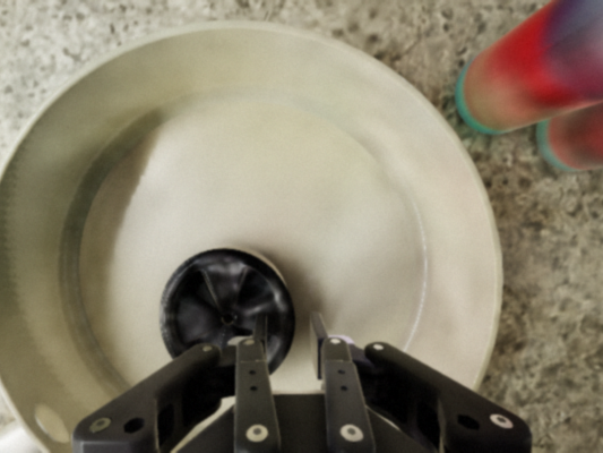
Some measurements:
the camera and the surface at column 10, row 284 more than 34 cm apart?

nope

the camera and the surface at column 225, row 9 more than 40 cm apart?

nope

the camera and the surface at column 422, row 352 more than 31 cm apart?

nope

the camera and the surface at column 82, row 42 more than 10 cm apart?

yep

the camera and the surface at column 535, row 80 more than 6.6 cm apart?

yep

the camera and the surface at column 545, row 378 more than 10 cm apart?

yep

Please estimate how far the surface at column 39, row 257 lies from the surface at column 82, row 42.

roughly 14.9 cm

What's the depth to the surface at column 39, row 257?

roughly 16.3 cm

